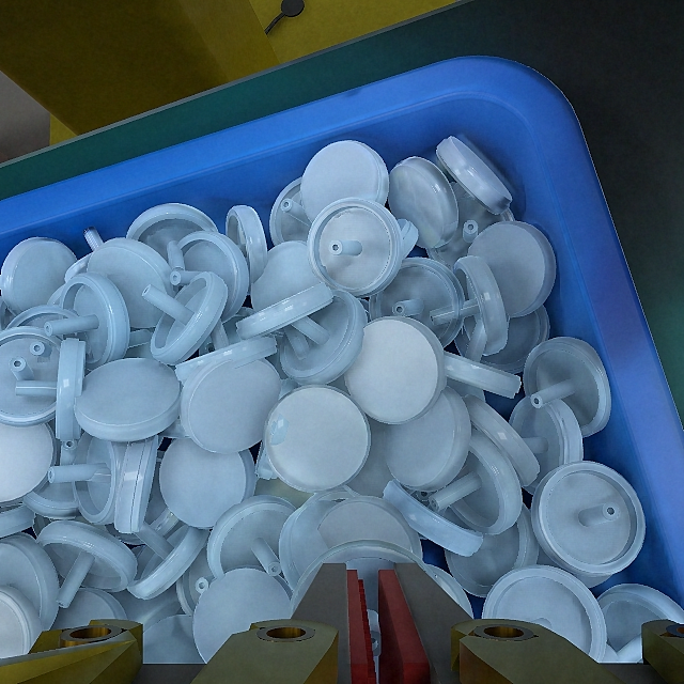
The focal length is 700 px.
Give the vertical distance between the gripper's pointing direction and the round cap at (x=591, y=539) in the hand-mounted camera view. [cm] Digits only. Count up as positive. 0.6
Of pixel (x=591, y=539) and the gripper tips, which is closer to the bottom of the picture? The gripper tips.
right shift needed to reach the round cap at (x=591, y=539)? Yes.
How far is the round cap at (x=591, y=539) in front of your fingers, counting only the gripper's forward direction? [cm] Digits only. 6.9
